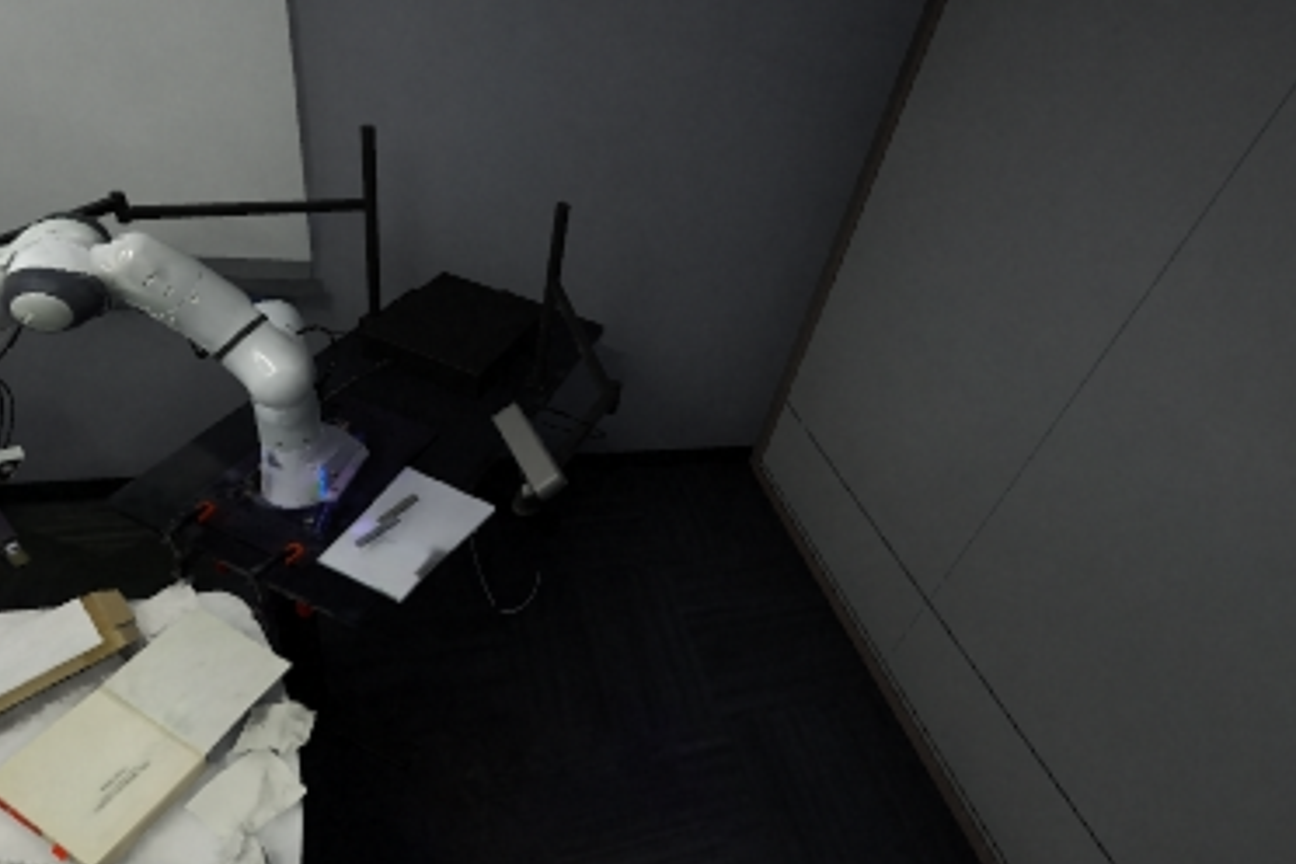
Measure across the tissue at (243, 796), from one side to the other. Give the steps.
Actual size ~ 11.3 cm
Edges: (225, 770), (264, 824)
Size in pixels = sqrt((264 - 225)**2 + (824 - 770)**2) = 67 px
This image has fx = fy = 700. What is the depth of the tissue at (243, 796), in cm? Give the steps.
Distance from the camera = focal length * actual size / size in pixels = 700 * 11.3 / 67 = 118.1 cm
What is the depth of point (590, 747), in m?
2.024
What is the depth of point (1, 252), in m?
1.018
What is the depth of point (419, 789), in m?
1.856
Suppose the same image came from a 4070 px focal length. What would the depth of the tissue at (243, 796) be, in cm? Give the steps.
Distance from the camera = focal length * actual size / size in pixels = 4070 * 11.3 / 67 = 686.4 cm
